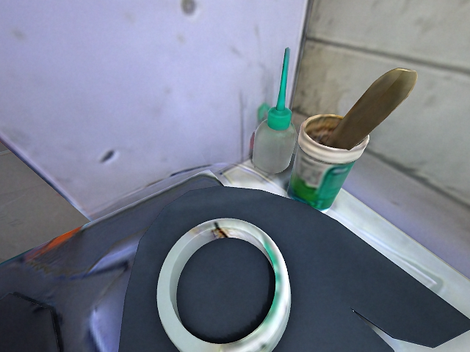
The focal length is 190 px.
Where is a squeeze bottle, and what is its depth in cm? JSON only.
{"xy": [268, 139], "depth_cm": 20.4}
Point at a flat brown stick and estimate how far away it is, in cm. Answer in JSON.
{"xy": [360, 127], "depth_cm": 11.2}
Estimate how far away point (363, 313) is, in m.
0.123
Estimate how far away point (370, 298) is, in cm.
12.7
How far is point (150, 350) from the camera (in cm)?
11.3
